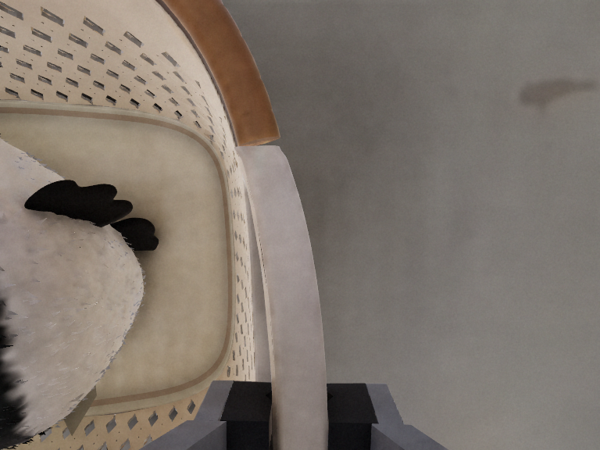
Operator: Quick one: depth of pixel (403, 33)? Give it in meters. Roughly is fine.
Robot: The depth is 0.22 m.
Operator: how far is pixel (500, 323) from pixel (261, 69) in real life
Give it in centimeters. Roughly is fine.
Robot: It comes to 22 cm.
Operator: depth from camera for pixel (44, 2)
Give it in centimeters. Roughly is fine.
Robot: About 11 cm from the camera.
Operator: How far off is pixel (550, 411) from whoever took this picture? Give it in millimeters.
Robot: That's 246 mm.
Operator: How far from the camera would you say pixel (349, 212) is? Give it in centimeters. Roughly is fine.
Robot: Close to 23 cm.
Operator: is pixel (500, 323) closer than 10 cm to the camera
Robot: No
